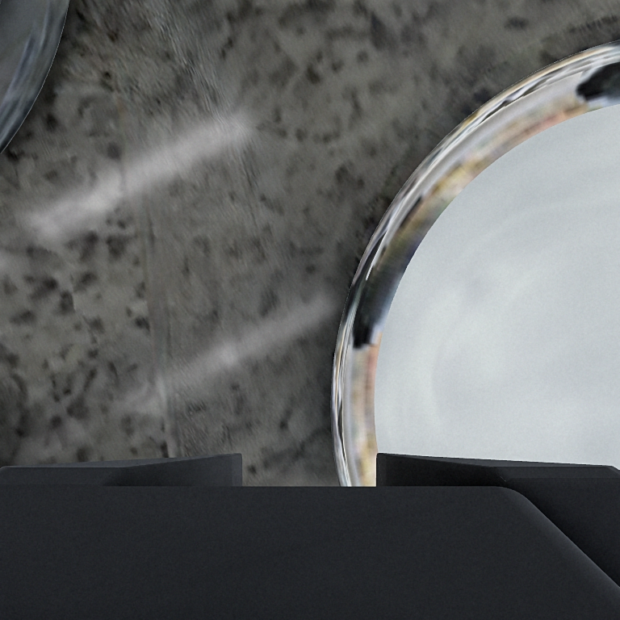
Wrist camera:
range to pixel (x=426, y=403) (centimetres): 20
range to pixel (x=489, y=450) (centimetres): 20
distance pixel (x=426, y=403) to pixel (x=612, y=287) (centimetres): 11
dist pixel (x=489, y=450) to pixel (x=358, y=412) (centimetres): 7
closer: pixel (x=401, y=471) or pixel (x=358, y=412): pixel (x=401, y=471)
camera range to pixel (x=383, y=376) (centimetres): 20
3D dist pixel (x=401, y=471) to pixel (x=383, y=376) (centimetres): 11
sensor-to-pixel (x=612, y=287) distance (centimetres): 20
